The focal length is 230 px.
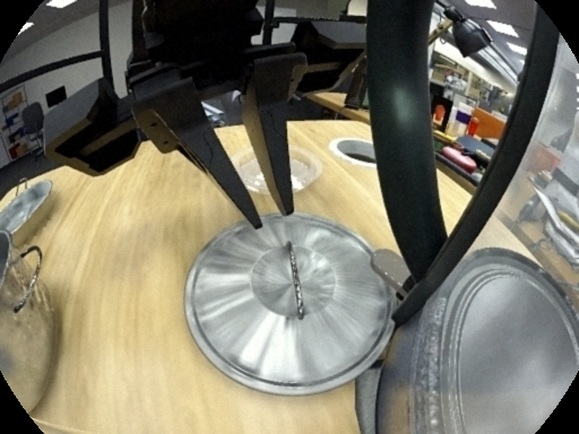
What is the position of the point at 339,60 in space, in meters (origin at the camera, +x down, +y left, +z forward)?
(-0.104, -0.033, 0.122)

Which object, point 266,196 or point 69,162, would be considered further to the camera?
point 266,196

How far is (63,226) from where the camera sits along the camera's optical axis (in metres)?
0.142

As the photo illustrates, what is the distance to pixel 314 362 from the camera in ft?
0.282

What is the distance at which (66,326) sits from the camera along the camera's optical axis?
3.11 inches

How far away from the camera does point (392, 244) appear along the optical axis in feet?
0.501

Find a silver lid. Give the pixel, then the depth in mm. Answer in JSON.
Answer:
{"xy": [282, 277], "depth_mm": 123}

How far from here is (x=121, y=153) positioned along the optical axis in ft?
0.364

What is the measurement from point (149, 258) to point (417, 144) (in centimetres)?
16.2

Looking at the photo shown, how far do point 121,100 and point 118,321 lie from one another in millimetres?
122

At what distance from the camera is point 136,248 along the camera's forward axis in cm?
13.5

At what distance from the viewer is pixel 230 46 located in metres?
0.097

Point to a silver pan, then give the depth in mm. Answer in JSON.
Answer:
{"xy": [35, 213], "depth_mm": 127}

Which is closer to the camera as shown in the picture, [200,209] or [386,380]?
[386,380]

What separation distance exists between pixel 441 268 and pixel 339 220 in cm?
10.2

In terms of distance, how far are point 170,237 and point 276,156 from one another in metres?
0.101

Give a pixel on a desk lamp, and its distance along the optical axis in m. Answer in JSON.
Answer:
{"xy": [467, 42], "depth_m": 0.394}

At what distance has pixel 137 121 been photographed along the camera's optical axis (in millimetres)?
75

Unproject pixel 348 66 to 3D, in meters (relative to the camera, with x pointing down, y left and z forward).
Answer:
(-0.100, -0.039, 0.123)

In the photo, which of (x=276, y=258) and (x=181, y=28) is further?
(x=276, y=258)
